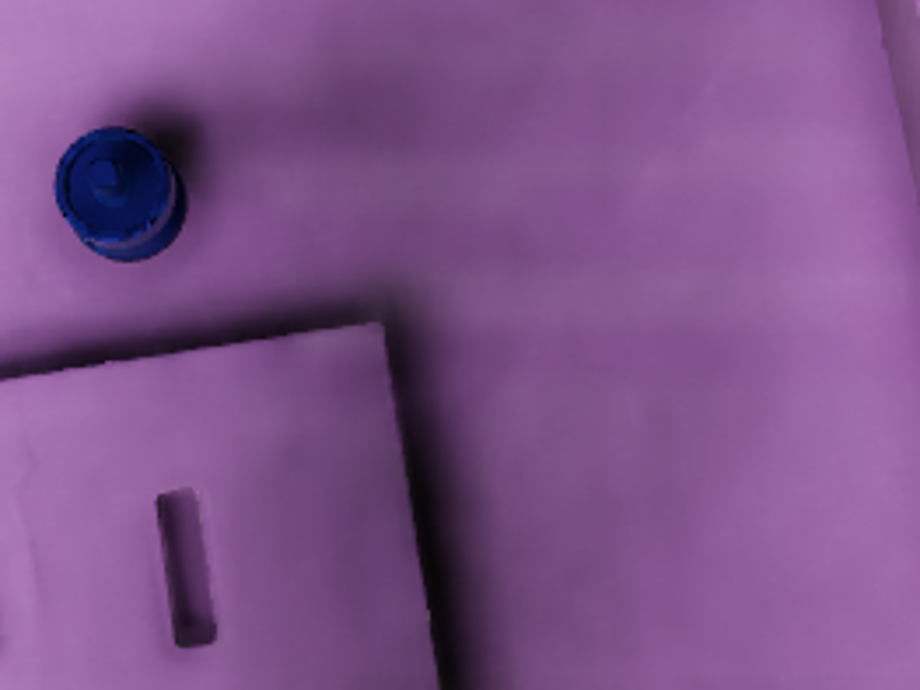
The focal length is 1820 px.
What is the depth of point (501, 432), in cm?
21.2
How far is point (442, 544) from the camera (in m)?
0.210
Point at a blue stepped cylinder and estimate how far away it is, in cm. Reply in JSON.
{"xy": [110, 187], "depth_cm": 19.6}
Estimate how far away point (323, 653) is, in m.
0.200
